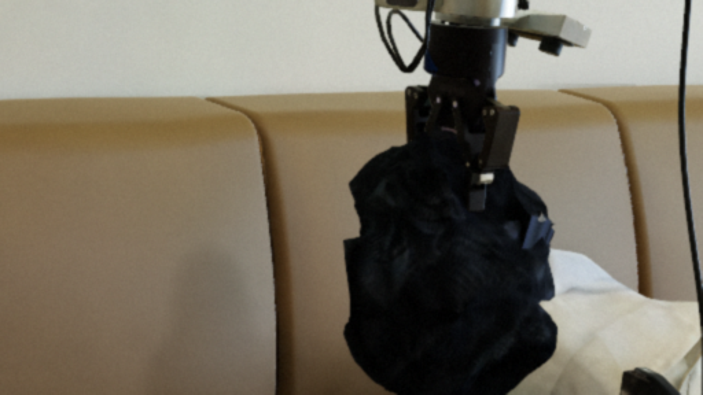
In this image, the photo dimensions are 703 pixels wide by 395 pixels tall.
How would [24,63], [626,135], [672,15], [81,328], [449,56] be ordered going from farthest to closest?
[672,15], [626,135], [24,63], [81,328], [449,56]

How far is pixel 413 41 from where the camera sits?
256.0 cm

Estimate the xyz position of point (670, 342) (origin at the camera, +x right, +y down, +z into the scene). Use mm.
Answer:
(367, 167, 2311)

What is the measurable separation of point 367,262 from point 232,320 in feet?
1.275

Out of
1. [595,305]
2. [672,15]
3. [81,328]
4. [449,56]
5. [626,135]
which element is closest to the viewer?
[449,56]

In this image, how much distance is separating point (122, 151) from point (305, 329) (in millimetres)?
305

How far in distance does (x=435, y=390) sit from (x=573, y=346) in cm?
47.3

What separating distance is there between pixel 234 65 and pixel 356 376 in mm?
399

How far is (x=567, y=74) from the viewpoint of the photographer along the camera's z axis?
2761 mm

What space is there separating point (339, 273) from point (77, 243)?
13.79 inches

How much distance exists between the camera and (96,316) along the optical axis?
2.056 metres

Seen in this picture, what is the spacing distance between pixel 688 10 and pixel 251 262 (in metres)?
1.088

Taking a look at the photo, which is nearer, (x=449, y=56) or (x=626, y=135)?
(x=449, y=56)

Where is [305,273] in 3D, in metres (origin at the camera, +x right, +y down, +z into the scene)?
(-0.052, 0.085, 2.251)

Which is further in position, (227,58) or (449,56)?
(227,58)

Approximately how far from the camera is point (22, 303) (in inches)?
78.74

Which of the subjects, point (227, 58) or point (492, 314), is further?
point (227, 58)

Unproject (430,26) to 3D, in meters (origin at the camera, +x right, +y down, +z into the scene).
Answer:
(0.072, -0.156, 1.830)

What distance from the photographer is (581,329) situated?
7.551 feet

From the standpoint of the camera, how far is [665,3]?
285.8 centimetres

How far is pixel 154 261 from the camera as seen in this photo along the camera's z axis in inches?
83.13

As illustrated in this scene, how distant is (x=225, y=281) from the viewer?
85.53 inches

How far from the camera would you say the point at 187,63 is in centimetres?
233.5
